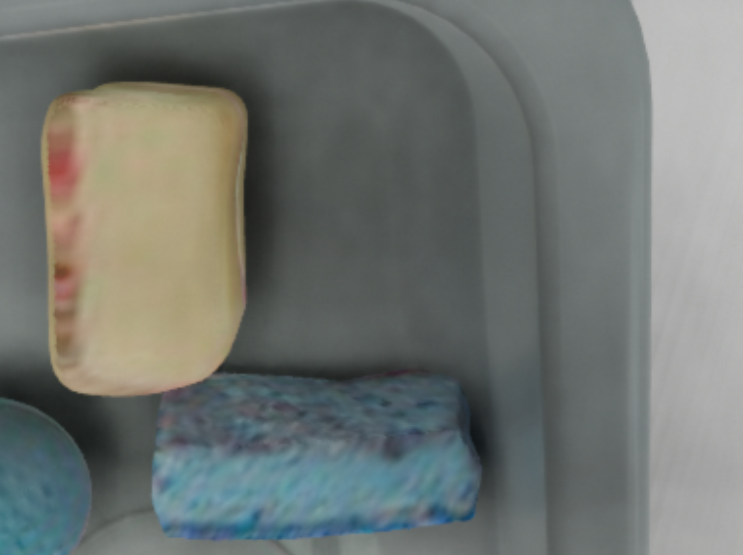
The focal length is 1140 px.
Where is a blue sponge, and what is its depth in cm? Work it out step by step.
Location: (420, 470)
Endpoints: (154, 458), (475, 451)
Apparent size = √((475 - 154)² + (458 - 451)²) = 321 px
True size ≈ 6.3 cm
Distance = focal length · true size / apparent size = 1140 · 6.3 / 321 = 22.4 cm
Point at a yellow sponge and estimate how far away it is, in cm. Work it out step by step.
Location: (184, 291)
Endpoints: (144, 82), (144, 394)
Apparent size = 394 - 82 = 312 px
True size ≈ 5.4 cm
Distance = focal length · true size / apparent size = 1140 · 5.4 / 312 = 19.7 cm
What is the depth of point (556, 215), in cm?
16.1
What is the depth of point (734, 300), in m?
0.170
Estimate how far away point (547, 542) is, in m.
0.187
